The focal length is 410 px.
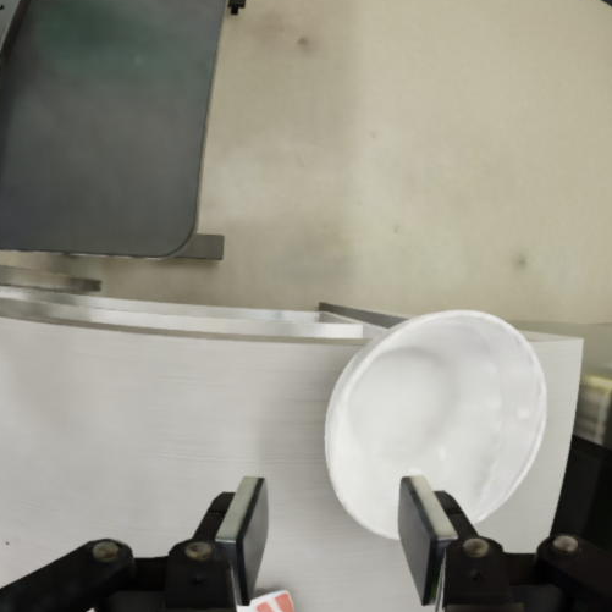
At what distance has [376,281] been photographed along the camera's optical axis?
121.6cm

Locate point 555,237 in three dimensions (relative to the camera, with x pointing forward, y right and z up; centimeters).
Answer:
(133.0, 94.4, 23.7)

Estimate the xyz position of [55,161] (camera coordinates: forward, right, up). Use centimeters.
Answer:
(18.2, -13.7, 7.3)

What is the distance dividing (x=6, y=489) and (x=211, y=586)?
277 mm

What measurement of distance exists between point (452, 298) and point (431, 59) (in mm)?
856

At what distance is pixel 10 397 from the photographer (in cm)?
22.5

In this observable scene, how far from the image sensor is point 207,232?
112.7cm

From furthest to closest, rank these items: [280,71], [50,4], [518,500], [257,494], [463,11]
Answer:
1. [463,11]
2. [280,71]
3. [518,500]
4. [50,4]
5. [257,494]

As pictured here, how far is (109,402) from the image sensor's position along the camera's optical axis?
0.238 m

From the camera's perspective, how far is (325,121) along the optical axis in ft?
3.825

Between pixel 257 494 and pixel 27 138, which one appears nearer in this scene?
pixel 257 494

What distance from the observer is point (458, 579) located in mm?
60

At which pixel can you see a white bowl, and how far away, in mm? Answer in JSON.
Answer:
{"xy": [390, 420], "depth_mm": 262}

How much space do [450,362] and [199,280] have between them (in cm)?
96.5

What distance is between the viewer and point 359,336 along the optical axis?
689mm

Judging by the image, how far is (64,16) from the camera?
0.175 meters

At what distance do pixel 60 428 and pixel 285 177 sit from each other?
3.400 ft

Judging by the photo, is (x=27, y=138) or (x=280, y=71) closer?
(x=27, y=138)
